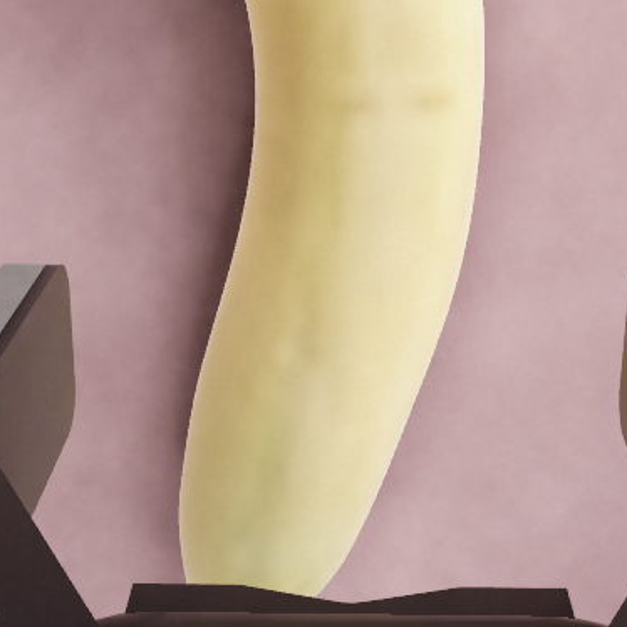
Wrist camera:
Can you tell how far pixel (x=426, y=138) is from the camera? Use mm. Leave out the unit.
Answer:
188
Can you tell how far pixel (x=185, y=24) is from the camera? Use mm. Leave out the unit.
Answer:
216
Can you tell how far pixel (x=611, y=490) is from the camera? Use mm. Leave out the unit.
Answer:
252
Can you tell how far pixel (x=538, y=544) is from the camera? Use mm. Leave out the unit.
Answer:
258
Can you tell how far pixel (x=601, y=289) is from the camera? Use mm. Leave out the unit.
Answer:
235
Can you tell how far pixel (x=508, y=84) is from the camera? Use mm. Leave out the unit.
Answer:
219
